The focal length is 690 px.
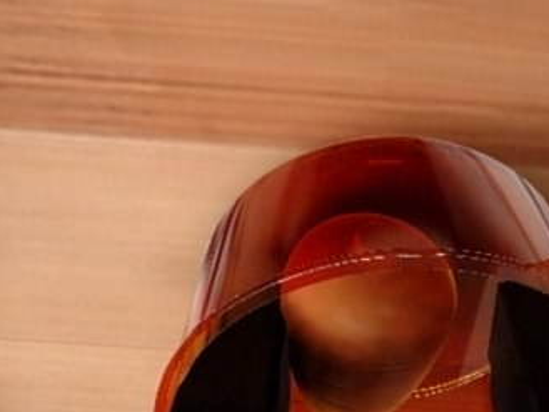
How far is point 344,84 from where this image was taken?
12.5cm

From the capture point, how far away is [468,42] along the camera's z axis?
0.118 meters

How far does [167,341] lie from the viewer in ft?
0.554

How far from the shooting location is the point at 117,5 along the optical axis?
11.8 cm

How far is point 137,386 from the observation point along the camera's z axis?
17.9 centimetres

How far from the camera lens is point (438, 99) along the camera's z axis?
12.5cm

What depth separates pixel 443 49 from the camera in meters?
0.119

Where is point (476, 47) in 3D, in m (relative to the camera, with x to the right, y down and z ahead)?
(0.036, -0.028, 0.119)

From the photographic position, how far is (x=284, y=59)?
0.401ft

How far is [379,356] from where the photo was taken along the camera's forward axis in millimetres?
119
